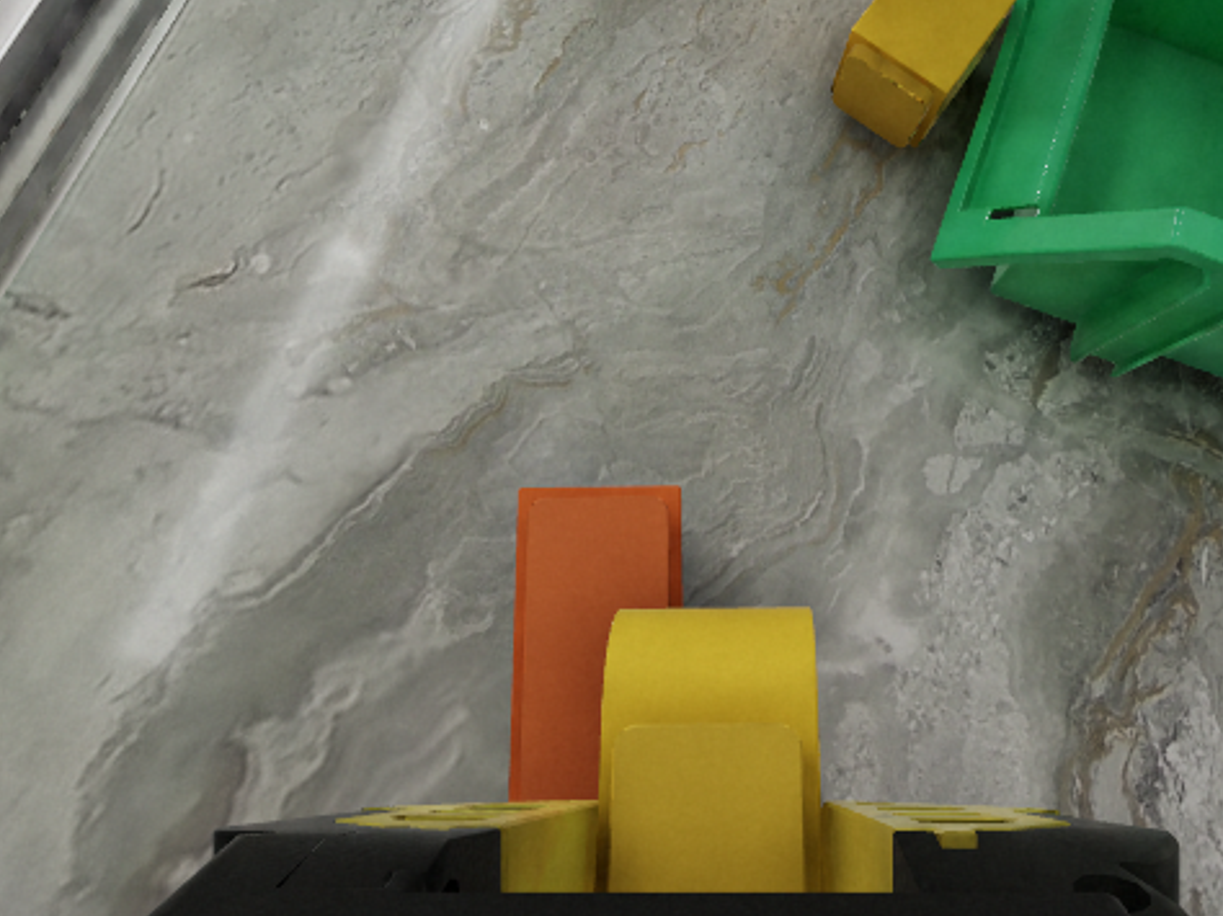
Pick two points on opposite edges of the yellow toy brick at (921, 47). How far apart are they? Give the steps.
Real size ≈ 3.5 cm
Endpoints: (865, 10), (967, 78)
Apparent size = sqrt((967 - 865)^2 + (78 - 10)^2) = 123 px
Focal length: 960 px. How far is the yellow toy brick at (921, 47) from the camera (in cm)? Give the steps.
Depth = focal length * real size / apparent size = 960 * 3.5 / 123 = 27.3 cm
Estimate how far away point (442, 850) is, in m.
0.07
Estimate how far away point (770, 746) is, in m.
0.13
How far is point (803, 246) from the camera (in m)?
0.28
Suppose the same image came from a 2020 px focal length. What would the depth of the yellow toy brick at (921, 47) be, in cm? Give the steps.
Depth = focal length * real size / apparent size = 2020 * 3.5 / 123 = 57.5 cm
